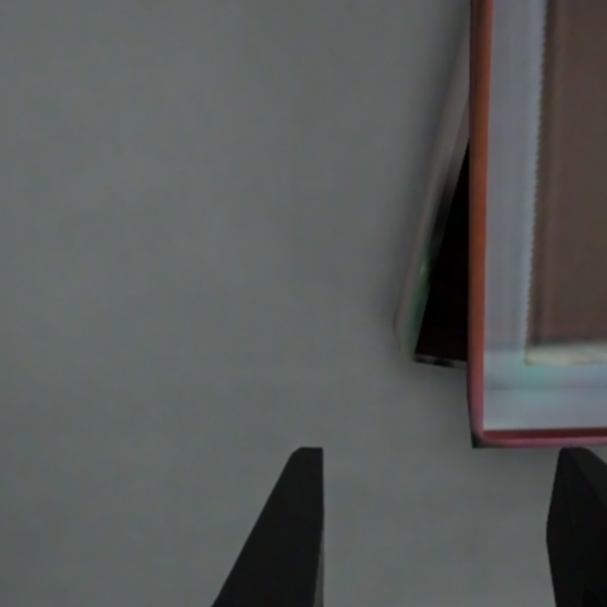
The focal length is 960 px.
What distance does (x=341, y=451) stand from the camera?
9.75 inches

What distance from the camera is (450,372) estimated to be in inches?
9.37

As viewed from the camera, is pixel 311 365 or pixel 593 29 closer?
pixel 593 29

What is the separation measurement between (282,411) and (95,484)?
0.053 m

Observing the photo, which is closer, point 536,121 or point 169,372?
point 536,121

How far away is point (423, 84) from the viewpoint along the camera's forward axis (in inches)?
8.18

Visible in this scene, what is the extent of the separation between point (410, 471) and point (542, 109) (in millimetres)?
105

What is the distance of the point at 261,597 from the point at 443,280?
0.159 m

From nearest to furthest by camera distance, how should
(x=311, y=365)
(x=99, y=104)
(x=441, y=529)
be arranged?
(x=99, y=104), (x=311, y=365), (x=441, y=529)

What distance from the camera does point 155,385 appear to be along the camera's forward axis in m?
0.239

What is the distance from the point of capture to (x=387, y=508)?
10.05 inches

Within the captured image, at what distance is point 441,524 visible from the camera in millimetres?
257

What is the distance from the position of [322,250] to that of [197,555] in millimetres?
94

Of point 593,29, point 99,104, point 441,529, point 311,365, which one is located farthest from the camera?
point 441,529

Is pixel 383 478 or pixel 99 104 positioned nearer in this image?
pixel 99 104

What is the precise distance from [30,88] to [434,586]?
6.58 inches

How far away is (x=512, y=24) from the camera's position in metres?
0.181

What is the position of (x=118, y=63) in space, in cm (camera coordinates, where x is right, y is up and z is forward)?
(-4.0, 5.2, 20.6)

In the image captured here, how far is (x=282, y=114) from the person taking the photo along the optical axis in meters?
0.211

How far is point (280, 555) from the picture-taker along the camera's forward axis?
0.080 meters

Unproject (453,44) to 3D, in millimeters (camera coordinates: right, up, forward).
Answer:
(32, 56, 204)

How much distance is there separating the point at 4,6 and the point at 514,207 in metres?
0.115

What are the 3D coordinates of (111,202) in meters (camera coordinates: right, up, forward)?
(-0.044, 0.023, 0.219)
